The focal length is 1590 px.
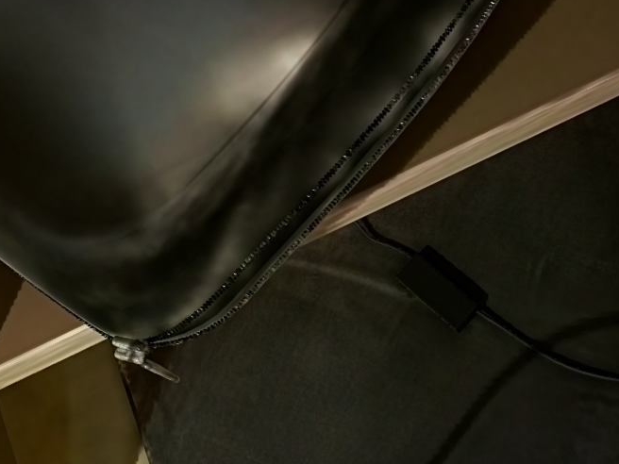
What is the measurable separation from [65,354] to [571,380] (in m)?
0.472

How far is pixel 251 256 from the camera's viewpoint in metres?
0.477

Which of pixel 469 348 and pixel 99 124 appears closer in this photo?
pixel 99 124

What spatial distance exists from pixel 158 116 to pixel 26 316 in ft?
0.479

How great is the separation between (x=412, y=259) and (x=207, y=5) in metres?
0.574

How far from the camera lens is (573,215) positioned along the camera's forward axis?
1016mm

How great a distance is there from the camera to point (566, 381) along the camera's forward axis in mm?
984

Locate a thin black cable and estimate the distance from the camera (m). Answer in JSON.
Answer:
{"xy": [455, 306], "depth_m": 1.007}

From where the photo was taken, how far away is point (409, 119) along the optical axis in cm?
48.8

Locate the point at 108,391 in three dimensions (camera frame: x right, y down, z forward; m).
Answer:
(-0.136, 0.109, 1.082)

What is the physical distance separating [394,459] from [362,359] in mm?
69

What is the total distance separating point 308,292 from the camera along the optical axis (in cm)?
105.6

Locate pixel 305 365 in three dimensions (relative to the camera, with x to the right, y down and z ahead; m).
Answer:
(-0.003, 0.087, 1.041)

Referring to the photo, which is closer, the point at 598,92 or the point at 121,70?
the point at 121,70

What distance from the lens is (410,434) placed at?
3.293 feet

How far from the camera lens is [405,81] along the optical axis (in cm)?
47.8

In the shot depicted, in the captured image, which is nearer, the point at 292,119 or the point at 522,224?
the point at 292,119

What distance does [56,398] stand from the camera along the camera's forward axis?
1093 millimetres
